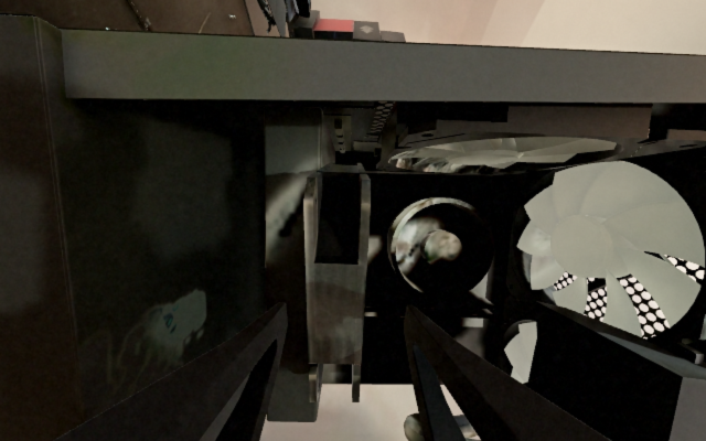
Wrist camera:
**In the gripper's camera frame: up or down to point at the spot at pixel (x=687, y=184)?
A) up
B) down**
A

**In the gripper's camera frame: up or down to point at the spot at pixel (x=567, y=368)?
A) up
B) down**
B

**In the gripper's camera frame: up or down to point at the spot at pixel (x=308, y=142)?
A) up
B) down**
A

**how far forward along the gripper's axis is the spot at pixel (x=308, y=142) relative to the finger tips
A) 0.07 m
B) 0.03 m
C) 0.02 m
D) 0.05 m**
D

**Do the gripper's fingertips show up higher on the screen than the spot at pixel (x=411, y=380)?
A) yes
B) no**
A

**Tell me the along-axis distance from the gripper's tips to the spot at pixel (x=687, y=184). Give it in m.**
0.02 m

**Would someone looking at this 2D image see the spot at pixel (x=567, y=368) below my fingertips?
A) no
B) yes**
B

